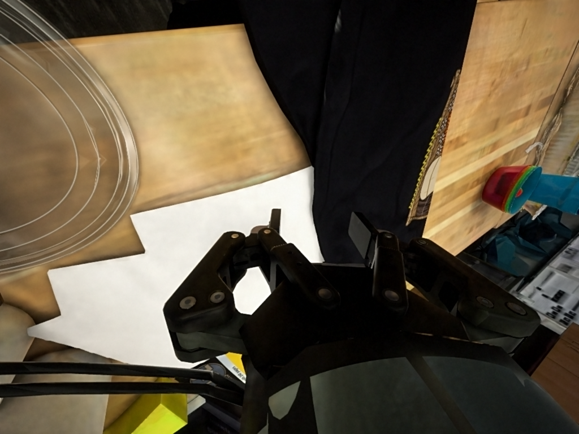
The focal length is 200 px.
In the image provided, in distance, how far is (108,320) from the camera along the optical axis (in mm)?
187

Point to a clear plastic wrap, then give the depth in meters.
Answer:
[541, 151], 0.604 meters

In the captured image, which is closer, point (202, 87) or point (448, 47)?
point (202, 87)

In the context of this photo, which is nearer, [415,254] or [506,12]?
[415,254]

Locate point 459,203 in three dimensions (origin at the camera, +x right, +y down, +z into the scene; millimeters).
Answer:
(428, -33, 496)

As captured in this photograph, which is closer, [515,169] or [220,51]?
[220,51]

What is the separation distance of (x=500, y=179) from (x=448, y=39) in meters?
0.422

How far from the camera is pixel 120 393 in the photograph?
9.1 centimetres

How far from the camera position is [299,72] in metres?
0.185

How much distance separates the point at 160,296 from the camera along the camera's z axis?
0.198 meters

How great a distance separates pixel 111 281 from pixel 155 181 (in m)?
0.100

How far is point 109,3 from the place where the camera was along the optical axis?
742 mm

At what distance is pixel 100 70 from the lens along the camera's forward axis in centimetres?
13.5

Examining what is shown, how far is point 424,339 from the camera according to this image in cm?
3.9

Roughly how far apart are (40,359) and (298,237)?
0.266 m

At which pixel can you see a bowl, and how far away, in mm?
(495, 185), 496 mm

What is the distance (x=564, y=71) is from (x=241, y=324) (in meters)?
0.889

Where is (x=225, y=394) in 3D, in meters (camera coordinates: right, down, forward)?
(-0.029, 0.081, 0.090)

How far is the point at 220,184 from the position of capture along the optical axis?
7.98 inches
